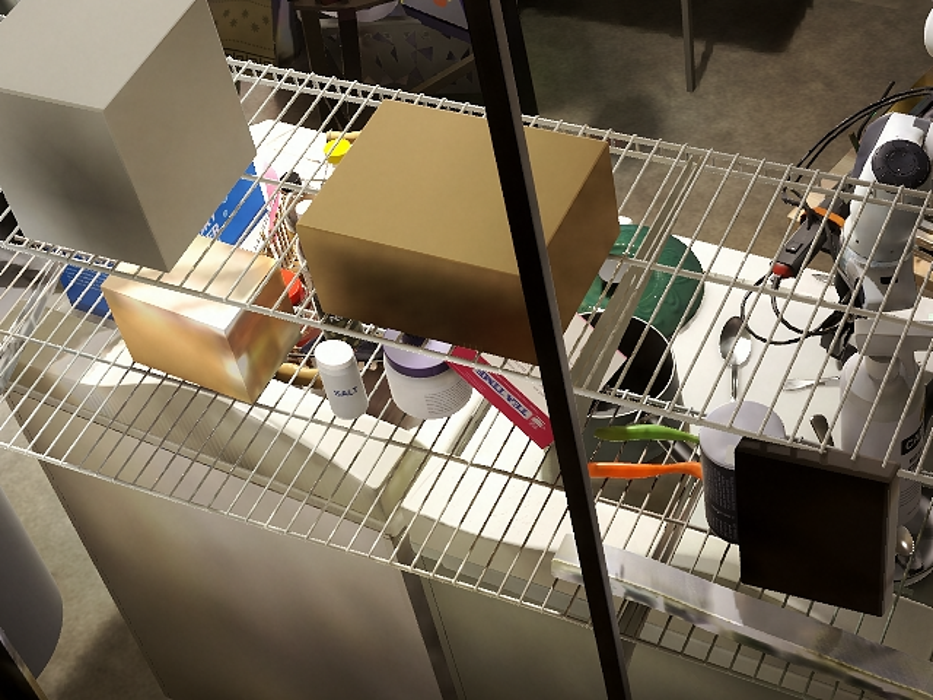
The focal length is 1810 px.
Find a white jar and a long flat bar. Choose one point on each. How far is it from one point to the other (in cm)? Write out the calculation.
White jar: pixel (420, 404), depth ≈ 200.2 cm
Long flat bar: pixel (809, 648), depth ≈ 172.0 cm
Difference in the image plane ≈ 43.9 cm
Depth difference = 200.2 - 172.0 = 28.2 cm
Distance = √(difference in the image plane² + depth difference²) = √(43.9² + 28.2²) = 52.2 cm
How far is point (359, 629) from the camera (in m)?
2.592
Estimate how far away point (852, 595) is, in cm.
153.0
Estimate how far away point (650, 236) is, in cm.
163.5
